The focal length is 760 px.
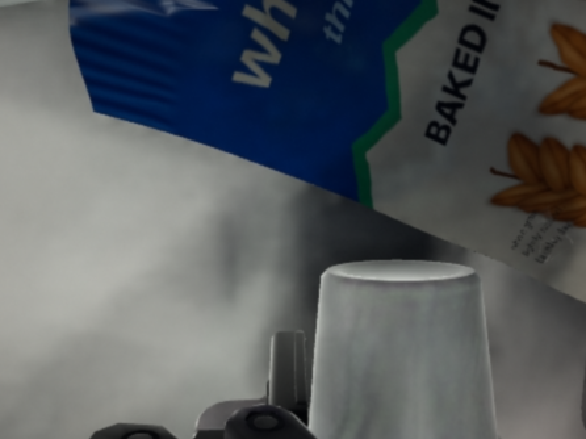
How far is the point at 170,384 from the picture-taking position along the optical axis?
0.193 meters

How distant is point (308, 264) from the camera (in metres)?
0.194

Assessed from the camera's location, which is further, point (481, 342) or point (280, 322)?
point (280, 322)

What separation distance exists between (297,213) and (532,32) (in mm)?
69

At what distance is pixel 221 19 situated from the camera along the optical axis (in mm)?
125

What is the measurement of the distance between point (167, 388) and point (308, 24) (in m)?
0.101

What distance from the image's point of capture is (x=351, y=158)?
151 mm

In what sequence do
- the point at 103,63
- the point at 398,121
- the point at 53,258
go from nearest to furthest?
the point at 103,63 → the point at 398,121 → the point at 53,258

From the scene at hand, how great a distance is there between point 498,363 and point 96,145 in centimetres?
12.3

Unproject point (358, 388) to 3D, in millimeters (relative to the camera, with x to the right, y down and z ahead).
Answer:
(14, 36, 164)

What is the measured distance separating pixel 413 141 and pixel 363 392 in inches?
2.13

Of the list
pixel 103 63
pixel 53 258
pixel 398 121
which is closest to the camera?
pixel 103 63

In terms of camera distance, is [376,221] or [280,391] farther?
[376,221]

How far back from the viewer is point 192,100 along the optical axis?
0.131m

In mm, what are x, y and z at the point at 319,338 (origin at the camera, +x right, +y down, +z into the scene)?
(6, 27, 175)

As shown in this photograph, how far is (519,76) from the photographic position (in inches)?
6.38

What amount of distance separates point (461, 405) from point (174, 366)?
0.236 feet

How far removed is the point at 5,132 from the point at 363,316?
0.090 metres

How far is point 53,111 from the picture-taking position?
172 mm

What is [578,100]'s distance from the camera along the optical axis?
16.6 cm

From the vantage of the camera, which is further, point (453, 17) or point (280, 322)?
point (280, 322)

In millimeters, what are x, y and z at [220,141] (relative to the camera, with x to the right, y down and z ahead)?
(-13, -14, 137)

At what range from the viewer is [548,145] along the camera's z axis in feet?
0.545
